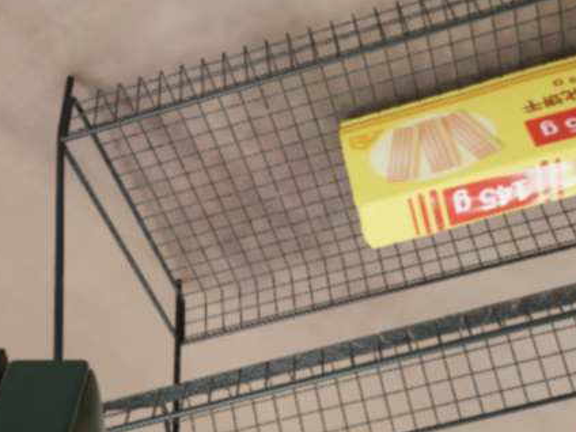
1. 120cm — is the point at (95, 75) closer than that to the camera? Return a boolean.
True
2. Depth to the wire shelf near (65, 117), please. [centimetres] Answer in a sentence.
That's 48.6cm.
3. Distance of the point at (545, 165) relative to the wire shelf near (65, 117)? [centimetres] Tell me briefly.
About 26.0cm.
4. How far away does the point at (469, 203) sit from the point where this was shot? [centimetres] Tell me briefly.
Somewhere near 47.0cm.
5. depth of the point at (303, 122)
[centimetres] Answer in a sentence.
It's about 52.6cm away.
